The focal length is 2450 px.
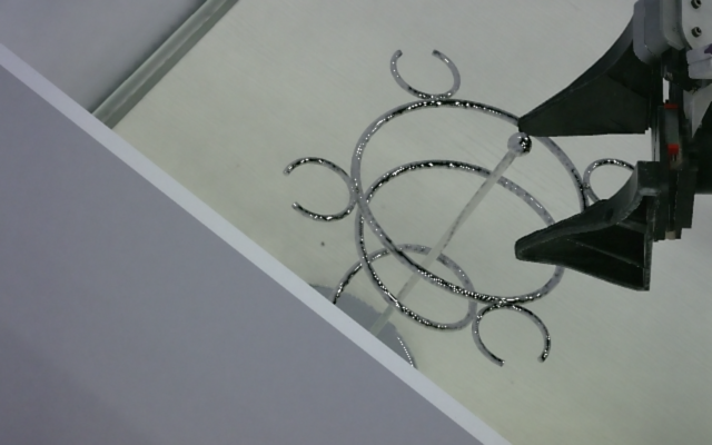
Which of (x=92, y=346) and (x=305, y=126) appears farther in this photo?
(x=305, y=126)

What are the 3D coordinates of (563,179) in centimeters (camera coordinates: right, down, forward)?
(15.6, -3.2, 184.7)

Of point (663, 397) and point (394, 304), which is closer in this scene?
point (394, 304)

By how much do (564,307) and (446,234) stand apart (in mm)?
292

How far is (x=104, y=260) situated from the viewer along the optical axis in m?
0.596

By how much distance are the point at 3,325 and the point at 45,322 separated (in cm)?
1.7

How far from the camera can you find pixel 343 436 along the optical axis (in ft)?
1.928

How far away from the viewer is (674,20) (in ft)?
4.402

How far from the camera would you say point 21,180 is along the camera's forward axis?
59.4 centimetres

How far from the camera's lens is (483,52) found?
189.0 centimetres

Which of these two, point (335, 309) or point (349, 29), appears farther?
point (349, 29)

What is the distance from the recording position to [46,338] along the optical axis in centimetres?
63.1

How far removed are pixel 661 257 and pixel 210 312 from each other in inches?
50.43

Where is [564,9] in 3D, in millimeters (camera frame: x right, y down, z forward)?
(166, -169, 1946)

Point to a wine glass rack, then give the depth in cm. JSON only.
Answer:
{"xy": [356, 312], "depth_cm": 168.5}

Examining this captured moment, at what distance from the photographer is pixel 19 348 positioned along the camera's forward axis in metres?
0.640

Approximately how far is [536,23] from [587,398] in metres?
0.337

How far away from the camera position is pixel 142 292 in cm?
59.6
